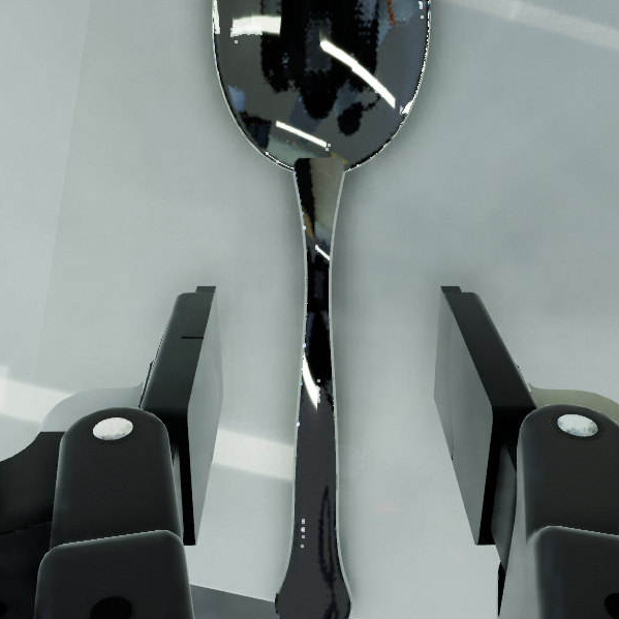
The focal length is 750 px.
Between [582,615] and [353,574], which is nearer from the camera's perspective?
[582,615]

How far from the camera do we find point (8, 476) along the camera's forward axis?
8.4cm

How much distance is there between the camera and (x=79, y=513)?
71 millimetres

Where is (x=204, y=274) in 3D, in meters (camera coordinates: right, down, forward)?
(-0.021, -0.007, 0.148)

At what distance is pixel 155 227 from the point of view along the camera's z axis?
0.145 meters

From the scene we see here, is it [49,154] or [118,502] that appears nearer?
[118,502]

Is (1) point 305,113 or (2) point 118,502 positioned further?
(1) point 305,113

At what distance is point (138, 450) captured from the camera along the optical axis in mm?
80

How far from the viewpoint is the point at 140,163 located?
140 millimetres

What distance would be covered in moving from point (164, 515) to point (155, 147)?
86mm

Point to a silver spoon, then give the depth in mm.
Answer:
[328,109], 135 mm

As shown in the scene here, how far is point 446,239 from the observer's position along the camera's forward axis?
0.145 m

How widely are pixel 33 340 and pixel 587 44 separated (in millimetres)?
120

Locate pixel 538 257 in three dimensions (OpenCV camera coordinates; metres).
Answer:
(0.045, -0.010, 0.147)

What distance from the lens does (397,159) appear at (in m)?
0.140

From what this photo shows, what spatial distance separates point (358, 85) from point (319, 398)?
0.194 ft

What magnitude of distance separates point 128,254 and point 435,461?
0.078 metres

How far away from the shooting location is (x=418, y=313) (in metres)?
0.151
